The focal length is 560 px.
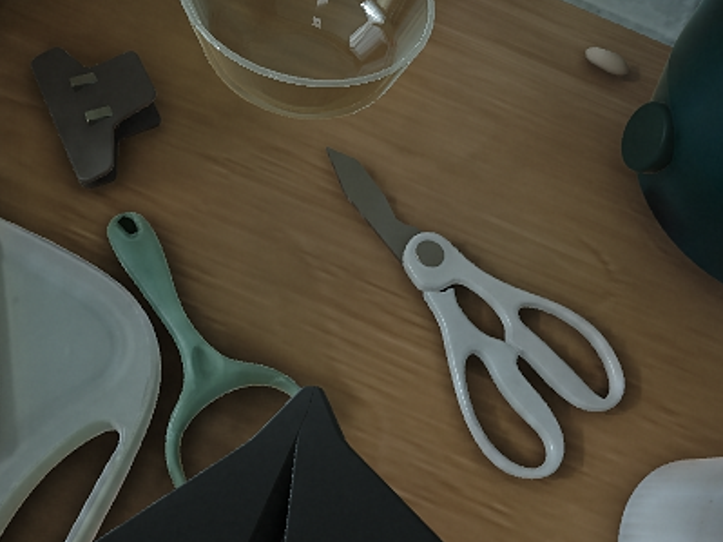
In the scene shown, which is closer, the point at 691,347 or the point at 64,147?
the point at 64,147

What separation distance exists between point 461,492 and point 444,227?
5.09 inches

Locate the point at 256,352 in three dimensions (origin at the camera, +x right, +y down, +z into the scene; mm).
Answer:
(-47, 36, 245)

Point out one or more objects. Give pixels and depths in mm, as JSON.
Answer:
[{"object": "clear bowl", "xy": [339, 17], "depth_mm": 324}, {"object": "white scissors", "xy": [414, 245], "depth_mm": 275}, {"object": "green peeler", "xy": [145, 247], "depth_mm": 244}, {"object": "white cutting board", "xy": [51, 403], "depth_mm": 204}, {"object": "grey bag clip", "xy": [77, 102], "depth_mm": 268}]

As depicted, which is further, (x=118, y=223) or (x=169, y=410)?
(x=118, y=223)

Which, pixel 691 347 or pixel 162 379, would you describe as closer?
pixel 162 379

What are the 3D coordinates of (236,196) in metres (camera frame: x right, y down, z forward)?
(-0.062, -0.037, 0.276)

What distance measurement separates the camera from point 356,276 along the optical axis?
27.1 centimetres

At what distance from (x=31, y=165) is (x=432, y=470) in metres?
0.231

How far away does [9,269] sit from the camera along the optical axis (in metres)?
0.222

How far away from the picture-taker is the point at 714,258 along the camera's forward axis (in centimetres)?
28.7

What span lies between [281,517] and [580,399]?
216 mm

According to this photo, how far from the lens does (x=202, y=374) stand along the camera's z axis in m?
0.216

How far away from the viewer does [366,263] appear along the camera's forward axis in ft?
0.901

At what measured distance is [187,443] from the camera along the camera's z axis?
22.4 centimetres

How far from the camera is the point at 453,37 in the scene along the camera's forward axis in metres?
0.355

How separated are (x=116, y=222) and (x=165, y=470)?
111mm

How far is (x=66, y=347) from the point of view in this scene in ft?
0.702
